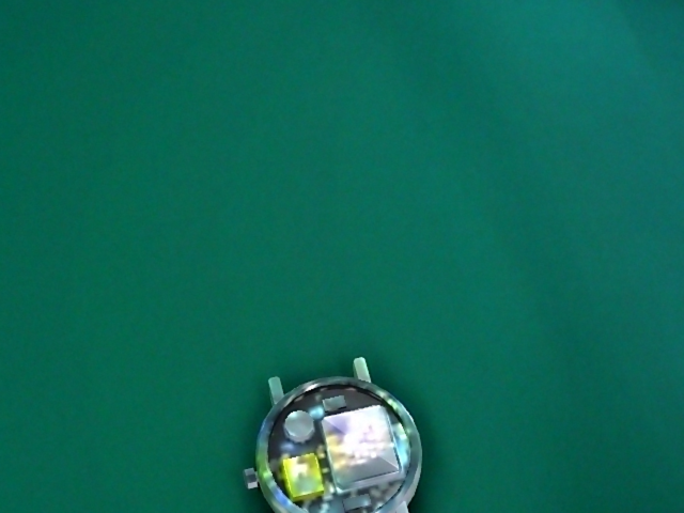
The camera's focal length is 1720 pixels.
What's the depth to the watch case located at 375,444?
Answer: 15.0 inches
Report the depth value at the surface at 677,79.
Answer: 17.4 inches
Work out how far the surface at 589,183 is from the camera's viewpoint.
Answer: 16.8 inches
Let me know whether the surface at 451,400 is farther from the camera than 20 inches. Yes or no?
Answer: no
